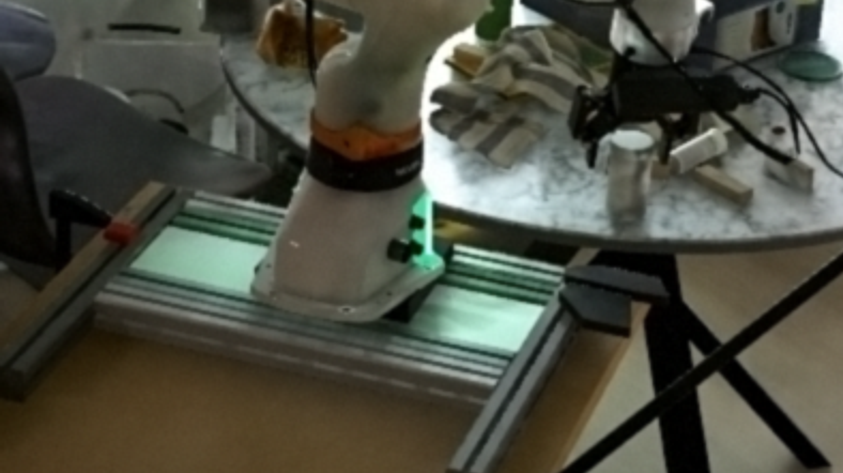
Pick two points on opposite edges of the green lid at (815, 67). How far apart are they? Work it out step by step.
Real size ≈ 8.5 cm
Edge pixels: (778, 67), (842, 67)
Size in pixels = 842 - 778 = 64 px
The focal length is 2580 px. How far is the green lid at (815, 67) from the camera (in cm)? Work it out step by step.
Distance from the camera = focal length × real size / size in pixels = 2580 × 8.5 / 64 = 342.7 cm
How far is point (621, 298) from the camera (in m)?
2.732
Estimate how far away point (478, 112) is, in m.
3.146
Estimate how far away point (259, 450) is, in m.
2.499
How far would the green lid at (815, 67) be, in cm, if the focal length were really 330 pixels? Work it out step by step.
Distance from the camera = focal length × real size / size in pixels = 330 × 8.5 / 64 = 43.8 cm
